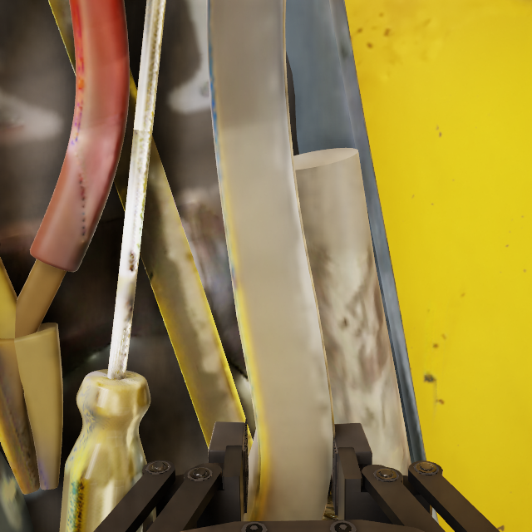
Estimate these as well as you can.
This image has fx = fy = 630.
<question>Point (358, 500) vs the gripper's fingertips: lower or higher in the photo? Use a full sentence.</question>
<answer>Point (358, 500) is lower in the photo.</answer>
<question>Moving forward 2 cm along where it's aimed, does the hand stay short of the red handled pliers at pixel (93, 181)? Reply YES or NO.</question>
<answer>YES</answer>
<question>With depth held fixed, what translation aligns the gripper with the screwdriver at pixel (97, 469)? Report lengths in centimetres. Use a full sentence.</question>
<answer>To face the screwdriver head-on, the hand should translate 6.1 cm left and 2.3 cm down.</answer>
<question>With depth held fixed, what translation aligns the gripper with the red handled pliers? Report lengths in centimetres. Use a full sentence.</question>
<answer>For the TCP to aim directly at the red handled pliers, the required in-plane correction is 5.9 cm left and 6.9 cm up.</answer>
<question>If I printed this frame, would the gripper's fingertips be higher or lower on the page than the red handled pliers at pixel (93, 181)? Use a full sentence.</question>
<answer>The gripper's fingertips are lower in the frame.</answer>
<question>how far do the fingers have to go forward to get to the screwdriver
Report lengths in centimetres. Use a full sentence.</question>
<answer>Measured along the approach axis, the fingertips are short of the screwdriver by 2.7 cm.</answer>
